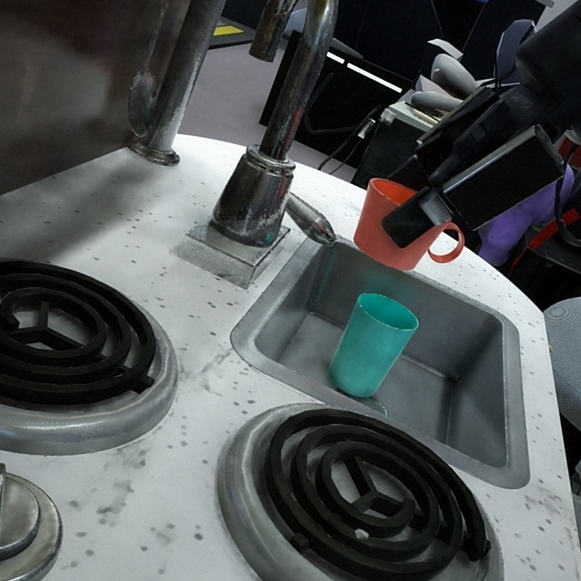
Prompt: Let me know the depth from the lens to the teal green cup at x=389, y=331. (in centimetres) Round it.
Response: About 52 centimeters.

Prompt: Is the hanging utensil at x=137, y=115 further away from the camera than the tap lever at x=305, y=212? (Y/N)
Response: N.

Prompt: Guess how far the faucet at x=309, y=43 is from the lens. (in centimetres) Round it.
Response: About 45 centimeters.

